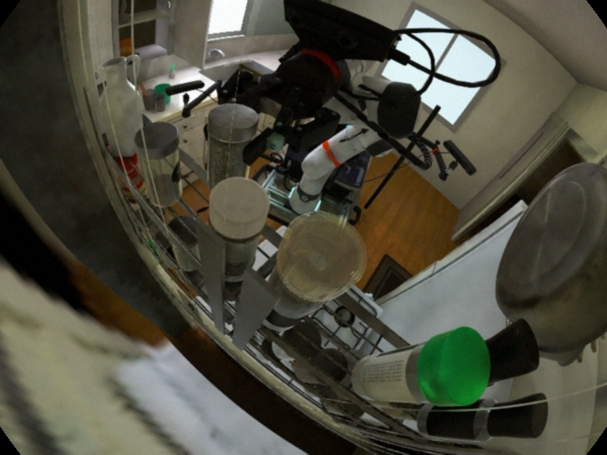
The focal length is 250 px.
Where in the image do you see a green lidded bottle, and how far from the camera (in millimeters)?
(386, 374), 169 millimeters

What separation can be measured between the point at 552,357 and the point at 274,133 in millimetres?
471

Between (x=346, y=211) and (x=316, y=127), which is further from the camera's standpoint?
(x=346, y=211)

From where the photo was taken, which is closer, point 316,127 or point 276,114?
point 316,127

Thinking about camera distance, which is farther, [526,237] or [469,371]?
[526,237]

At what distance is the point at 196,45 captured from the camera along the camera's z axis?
1.179 metres

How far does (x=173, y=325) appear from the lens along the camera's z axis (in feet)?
4.127

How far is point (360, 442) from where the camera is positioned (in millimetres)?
518

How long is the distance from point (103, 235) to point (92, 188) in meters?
0.146

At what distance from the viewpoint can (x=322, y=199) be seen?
4.496 ft

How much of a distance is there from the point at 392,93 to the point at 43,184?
0.587 meters

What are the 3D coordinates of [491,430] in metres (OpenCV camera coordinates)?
(0.161, 0.174, 0.119)

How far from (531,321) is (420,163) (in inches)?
9.85

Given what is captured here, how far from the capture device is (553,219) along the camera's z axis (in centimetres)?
19.6

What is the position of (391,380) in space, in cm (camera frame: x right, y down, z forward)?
(6.8, 11.8, 16.0)

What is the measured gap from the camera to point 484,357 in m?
0.127

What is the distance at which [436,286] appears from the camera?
856mm

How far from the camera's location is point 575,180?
0.173m
